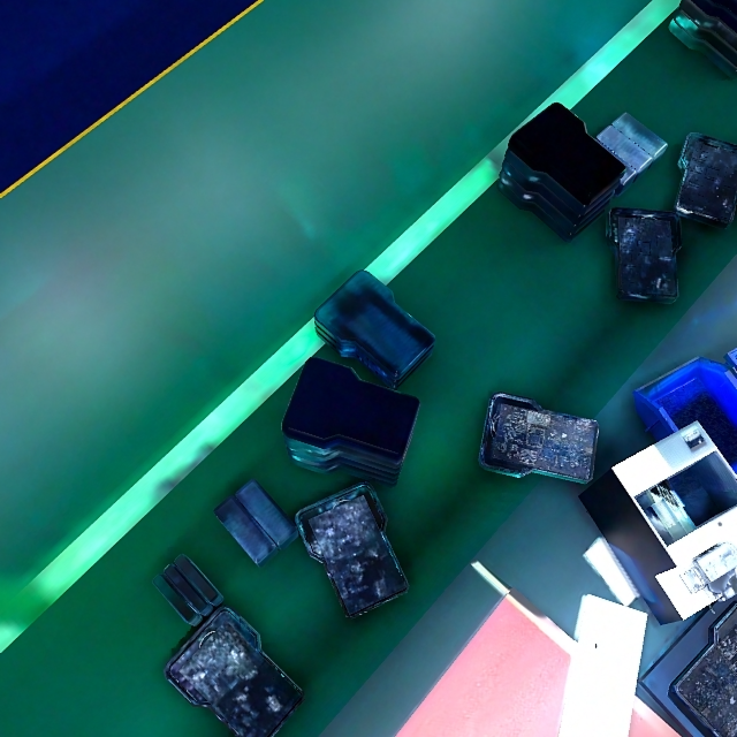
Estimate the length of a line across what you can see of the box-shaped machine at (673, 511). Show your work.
True span: about 19.7 cm
Edges: (636, 453), (728, 597)
Span in the image = sqrt((728 - 636)^2 + (597 - 453)^2) = 171 px
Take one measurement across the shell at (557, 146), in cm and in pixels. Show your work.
True span: about 14.5 cm
Edges: (530, 119), (604, 193)
Span in the image = sqrt((604 - 530)^2 + (193 - 119)^2) = 105 px
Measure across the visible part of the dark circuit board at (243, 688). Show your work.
True span: about 14.6 cm
Edges: (192, 636), (281, 726)
Span in the image = sqrt((281 - 192)^2 + (726 - 636)^2) = 127 px
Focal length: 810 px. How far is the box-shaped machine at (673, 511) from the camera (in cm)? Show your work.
Depth = focal length * true span / span in the image = 810 * 19.7 / 171 = 93.3 cm
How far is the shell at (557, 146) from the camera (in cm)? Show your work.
Depth = focal length * true span / span in the image = 810 * 14.5 / 105 = 111.9 cm
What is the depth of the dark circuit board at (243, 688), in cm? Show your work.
Depth = focal length * true span / span in the image = 810 * 14.6 / 127 = 93.1 cm
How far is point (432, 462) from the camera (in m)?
1.051
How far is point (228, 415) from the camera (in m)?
1.068
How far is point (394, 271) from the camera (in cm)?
115.5
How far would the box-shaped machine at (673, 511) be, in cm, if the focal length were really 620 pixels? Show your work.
Depth = focal length * true span / span in the image = 620 * 19.7 / 171 = 71.4 cm
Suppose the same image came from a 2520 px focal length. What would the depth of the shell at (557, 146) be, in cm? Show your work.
Depth = focal length * true span / span in the image = 2520 * 14.5 / 105 = 348.0 cm
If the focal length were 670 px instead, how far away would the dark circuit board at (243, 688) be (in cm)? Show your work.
Depth = focal length * true span / span in the image = 670 * 14.6 / 127 = 77.0 cm
